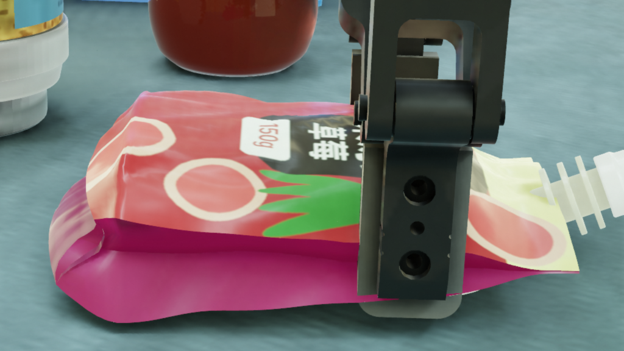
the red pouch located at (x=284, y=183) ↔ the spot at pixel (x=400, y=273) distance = 3.7 cm
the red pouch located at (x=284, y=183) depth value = 30.3 cm
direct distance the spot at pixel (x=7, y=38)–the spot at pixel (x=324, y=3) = 23.5 cm
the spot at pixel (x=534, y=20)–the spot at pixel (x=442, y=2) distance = 36.3 cm
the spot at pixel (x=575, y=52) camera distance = 54.5 cm
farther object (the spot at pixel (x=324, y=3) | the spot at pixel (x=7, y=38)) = the spot at pixel (x=324, y=3)
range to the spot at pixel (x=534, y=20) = 59.7 cm
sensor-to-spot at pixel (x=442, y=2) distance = 24.4 cm
